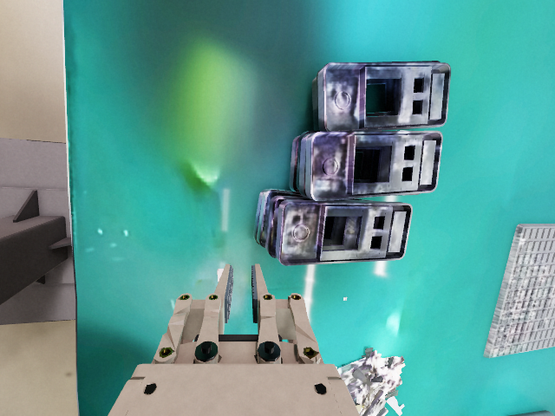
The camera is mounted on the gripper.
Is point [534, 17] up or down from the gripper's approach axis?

In gripper coordinates, pointing straight at point [534, 17] requires the gripper to move up.

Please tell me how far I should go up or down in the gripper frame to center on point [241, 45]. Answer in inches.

In the gripper's frame, the vertical correction needed to align with point [241, 45] is 8.1 in up.

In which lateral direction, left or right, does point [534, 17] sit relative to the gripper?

To grasp point [534, 17], the jaws have to slide right.

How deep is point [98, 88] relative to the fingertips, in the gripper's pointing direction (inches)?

Along the tool axis, point [98, 88] sits beyond the tool tip by 0.3 in.

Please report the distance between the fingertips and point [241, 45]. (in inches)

Distance from the claw tips to point [241, 45] is estimated at 8.2 in.

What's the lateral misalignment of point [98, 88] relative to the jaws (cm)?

The sideways correction needed to align the end effector with point [98, 88] is 11.8 cm left.

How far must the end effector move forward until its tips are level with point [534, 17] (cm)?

Along the tool axis, point [534, 17] sits beyond the tool tip by 10.5 cm.

